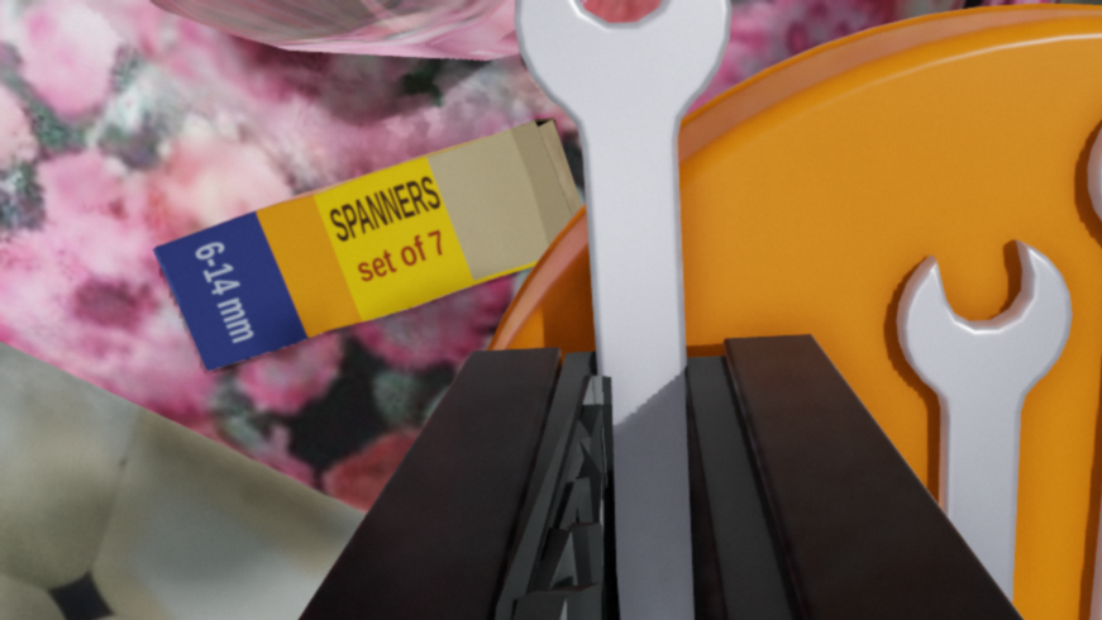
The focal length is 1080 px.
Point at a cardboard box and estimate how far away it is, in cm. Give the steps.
Position in the image: (261, 284)
Endpoints: (178, 307), (574, 181)
Size in the image = √((574 - 178)² + (307 - 181)²) = 416 px
Real size ≈ 11.2 cm
Depth = focal length × real size / size in the image = 1080 × 11.2 / 416 = 29.1 cm
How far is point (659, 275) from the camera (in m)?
0.07
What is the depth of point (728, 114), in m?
0.09
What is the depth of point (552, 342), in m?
0.09
